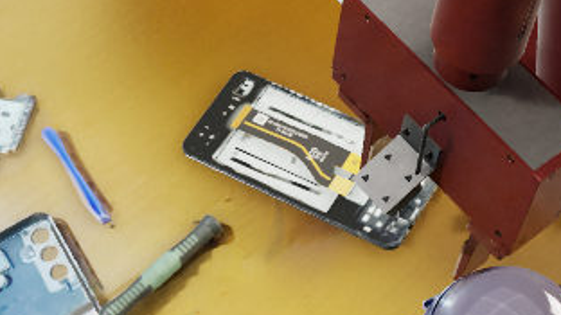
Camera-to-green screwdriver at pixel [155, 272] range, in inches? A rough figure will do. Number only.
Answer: 33
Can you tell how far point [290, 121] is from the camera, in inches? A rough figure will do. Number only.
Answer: 36
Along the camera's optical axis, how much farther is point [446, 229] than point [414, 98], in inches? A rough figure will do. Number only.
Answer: 7
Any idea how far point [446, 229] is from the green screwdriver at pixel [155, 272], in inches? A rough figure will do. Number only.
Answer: 7
